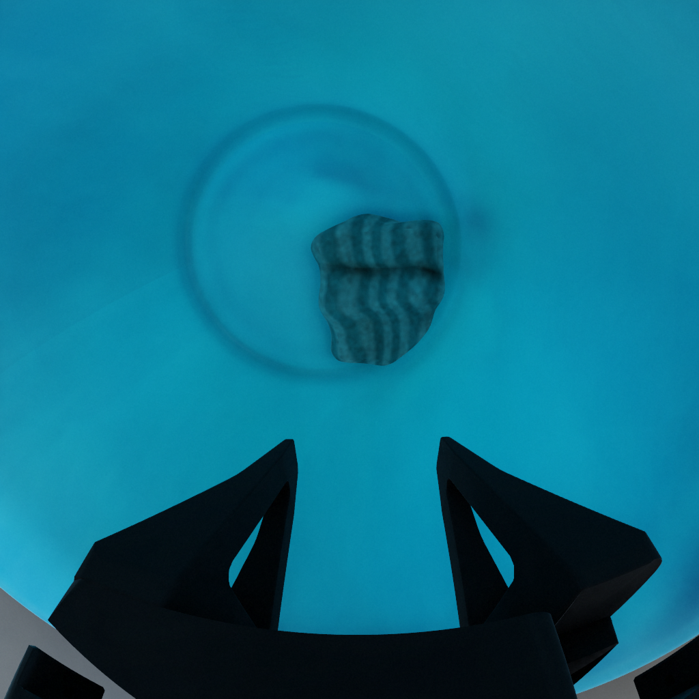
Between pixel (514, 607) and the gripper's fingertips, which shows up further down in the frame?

In the frame, pixel (514, 607) appears further down.

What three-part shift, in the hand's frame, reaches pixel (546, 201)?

7.1 cm to the right, 8.6 cm up and 3.9 cm forward, relative to the hand.

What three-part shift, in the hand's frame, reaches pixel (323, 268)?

2.9 cm to the left, 3.3 cm up and 16.6 cm forward, relative to the hand.

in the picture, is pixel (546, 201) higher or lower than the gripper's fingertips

In the picture, pixel (546, 201) appears higher than the gripper's fingertips.

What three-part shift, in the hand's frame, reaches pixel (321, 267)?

3.1 cm to the left, 3.3 cm up and 16.7 cm forward, relative to the hand.

